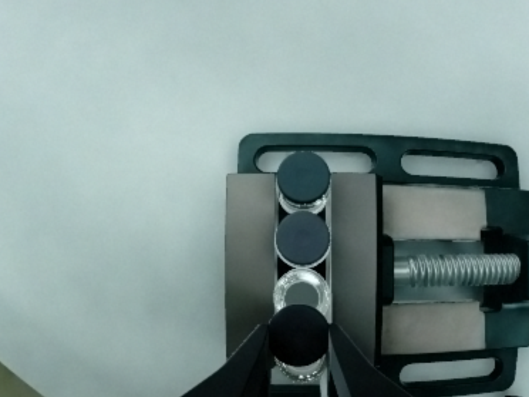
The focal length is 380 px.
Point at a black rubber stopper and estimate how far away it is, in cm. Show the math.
Position in the image: (296, 322)
Opposite edges: (298, 303), (298, 366)
Apparent span = 366 - 303 = 63 px
Physical span ~ 1.9 cm
Distance from the camera = focal length * physical span / apparent span = 380 * 1.9 / 63 = 11.5 cm
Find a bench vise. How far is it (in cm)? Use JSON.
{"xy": [369, 256], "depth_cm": 14.5}
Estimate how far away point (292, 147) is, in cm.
18.3
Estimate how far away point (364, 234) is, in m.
0.145
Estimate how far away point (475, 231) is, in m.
0.164
